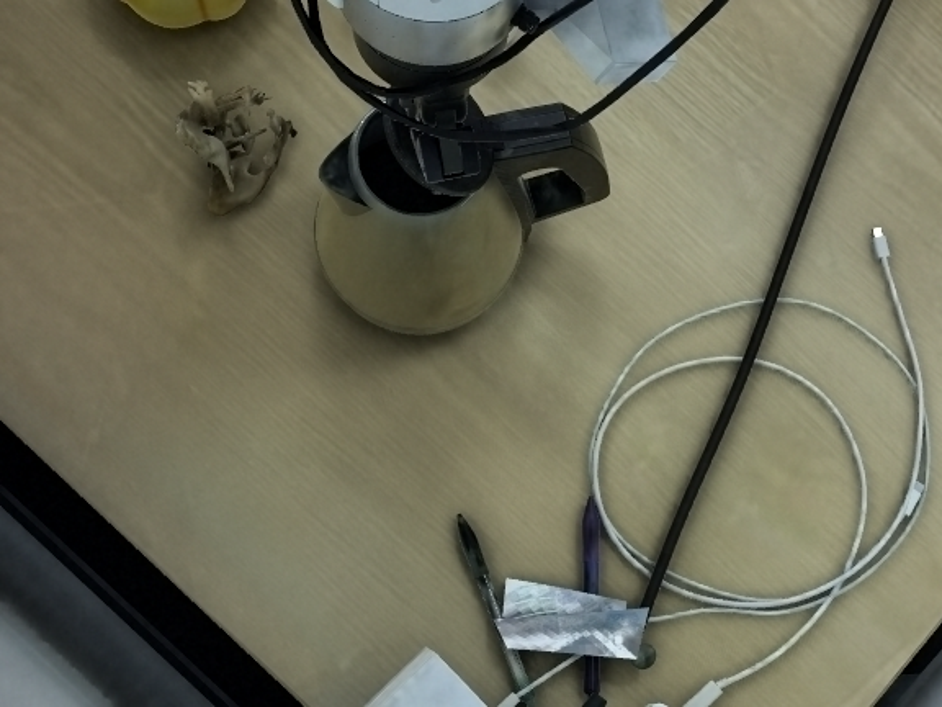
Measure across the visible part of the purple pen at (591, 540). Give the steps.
Actual size ~ 6.6 cm
Edge pixels: (591, 496), (591, 594)
Apparent size = 594 - 496 = 98 px
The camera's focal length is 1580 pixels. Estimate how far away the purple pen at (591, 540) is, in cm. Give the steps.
Distance from the camera = focal length * actual size / apparent size = 1580 * 6.6 / 98 = 106.4 cm
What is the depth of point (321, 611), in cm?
103.8
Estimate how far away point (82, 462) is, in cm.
104.0
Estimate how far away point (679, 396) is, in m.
1.101
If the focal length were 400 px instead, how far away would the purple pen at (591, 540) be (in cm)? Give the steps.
Distance from the camera = focal length * actual size / apparent size = 400 * 6.6 / 98 = 26.9 cm
